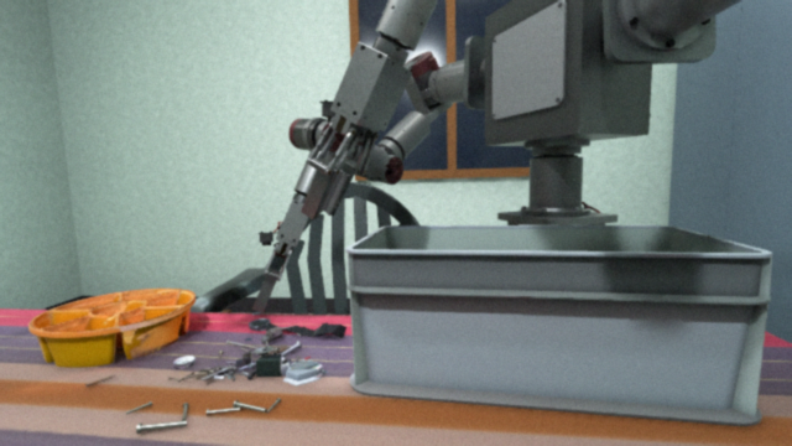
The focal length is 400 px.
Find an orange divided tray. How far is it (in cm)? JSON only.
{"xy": [72, 347], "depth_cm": 54.0}
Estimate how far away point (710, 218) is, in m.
1.800
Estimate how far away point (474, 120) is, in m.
2.389
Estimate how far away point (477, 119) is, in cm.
238.6
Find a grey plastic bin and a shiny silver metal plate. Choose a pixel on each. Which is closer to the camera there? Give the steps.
Grey plastic bin: pixel (703, 331), depth ≈ 40.2 cm
Shiny silver metal plate: pixel (305, 374), depth ≈ 49.8 cm
Depths: 40.2 < 49.8
Closer: grey plastic bin
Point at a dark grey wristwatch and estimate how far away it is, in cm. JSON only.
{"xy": [333, 330], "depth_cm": 62.2}
